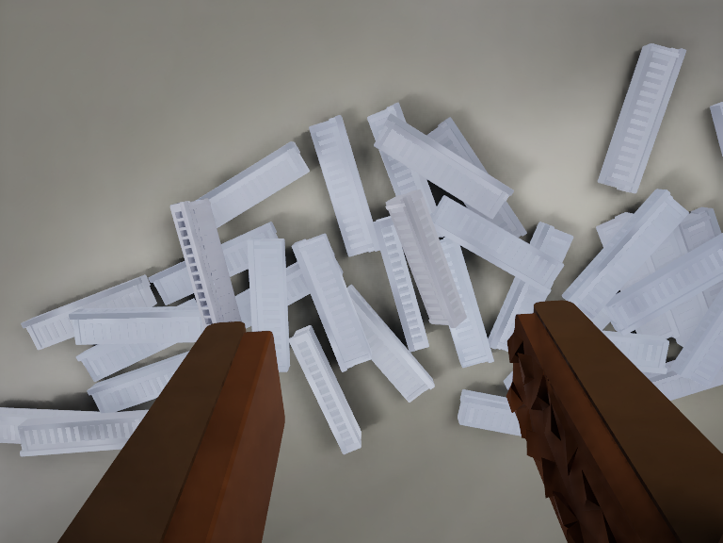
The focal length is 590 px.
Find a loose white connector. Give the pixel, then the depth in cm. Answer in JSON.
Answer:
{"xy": [110, 434], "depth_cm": 14.0}

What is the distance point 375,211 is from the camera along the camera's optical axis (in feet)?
0.45

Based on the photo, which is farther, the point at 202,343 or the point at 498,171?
the point at 498,171

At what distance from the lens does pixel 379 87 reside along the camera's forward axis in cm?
13.2

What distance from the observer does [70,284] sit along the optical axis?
0.14m

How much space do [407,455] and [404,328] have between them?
0.04 m

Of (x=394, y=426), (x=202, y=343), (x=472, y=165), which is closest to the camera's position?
(x=202, y=343)

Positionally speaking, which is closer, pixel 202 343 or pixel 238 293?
pixel 202 343

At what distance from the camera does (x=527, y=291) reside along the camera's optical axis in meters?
0.14

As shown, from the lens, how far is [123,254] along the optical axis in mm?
141

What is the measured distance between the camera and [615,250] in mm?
128

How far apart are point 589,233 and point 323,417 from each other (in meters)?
0.08

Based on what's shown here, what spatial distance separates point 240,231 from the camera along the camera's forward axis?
0.14 meters

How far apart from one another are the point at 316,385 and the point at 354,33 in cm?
8.0

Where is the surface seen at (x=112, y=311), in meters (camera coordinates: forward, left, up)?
(0.135, 0.057, -0.009)

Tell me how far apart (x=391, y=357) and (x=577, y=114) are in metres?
0.07

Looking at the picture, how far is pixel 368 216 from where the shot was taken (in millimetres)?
133

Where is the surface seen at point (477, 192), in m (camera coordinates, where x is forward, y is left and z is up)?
(0.127, -0.025, 0.017)
